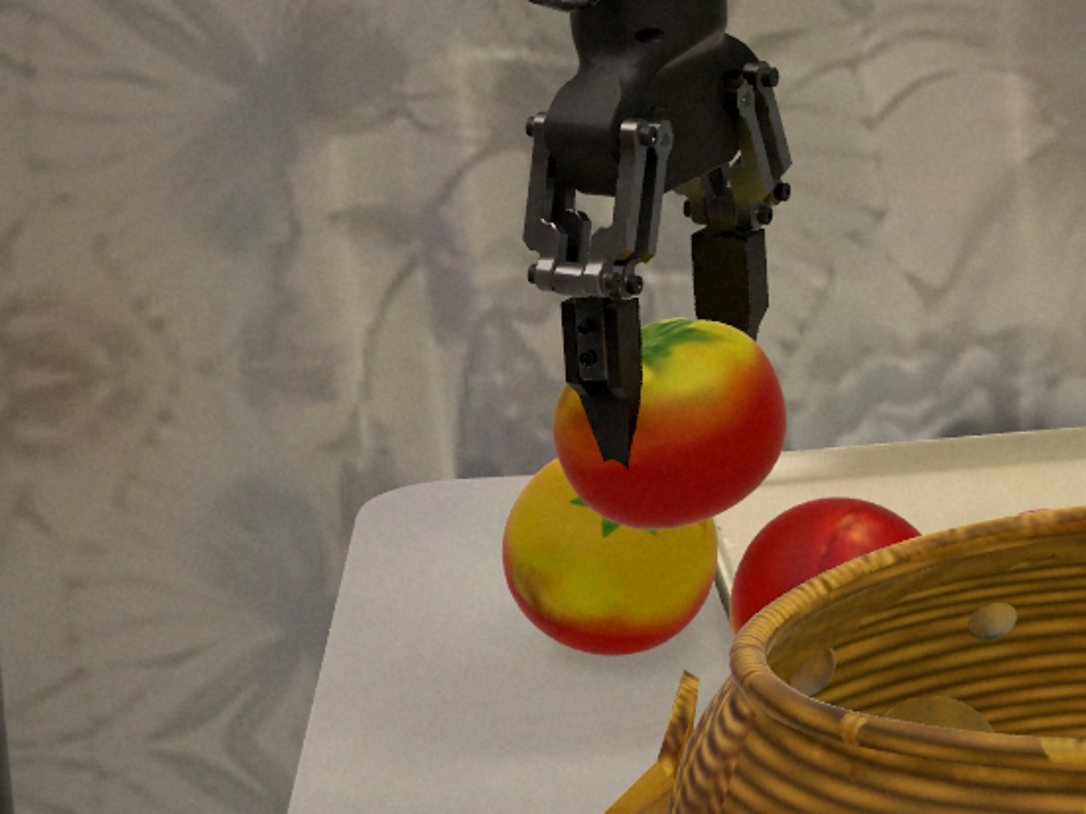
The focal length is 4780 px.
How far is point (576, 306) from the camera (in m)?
1.467
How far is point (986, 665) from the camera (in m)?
1.357
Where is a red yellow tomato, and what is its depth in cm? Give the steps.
Position in the image: (700, 383)
Edge pixels: (579, 498), (767, 357)
Size in the image = √((767 - 579)² + (498 - 357)²) = 235 px
Physical size ≈ 7.4 cm
Depth = focal length · physical size / size in the image = 4780 · 7.4 / 235 = 150.5 cm
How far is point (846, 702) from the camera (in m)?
1.338
